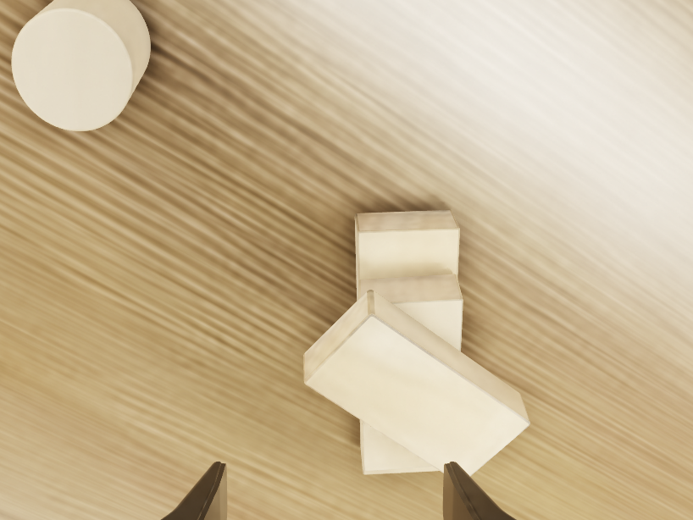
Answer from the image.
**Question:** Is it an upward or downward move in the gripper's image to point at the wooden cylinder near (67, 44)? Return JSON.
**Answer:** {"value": "up"}

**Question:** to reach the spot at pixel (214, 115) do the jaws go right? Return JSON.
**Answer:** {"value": false}

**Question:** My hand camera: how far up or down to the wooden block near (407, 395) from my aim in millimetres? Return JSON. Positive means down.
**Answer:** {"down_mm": -7}

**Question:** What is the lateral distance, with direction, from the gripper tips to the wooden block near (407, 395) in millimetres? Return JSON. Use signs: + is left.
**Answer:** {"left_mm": -21}

